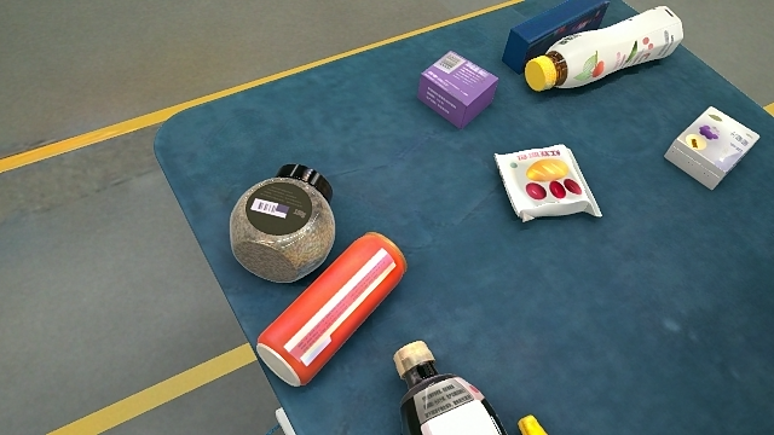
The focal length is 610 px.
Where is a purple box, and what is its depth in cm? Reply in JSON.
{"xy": [451, 93], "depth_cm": 69.5}
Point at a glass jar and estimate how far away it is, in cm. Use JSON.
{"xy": [294, 216], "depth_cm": 54.1}
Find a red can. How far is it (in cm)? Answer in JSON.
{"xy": [330, 314], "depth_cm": 50.4}
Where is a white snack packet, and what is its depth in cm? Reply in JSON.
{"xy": [546, 187], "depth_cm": 63.6}
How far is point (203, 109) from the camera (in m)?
0.703
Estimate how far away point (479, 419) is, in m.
0.448
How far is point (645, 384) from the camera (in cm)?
54.8
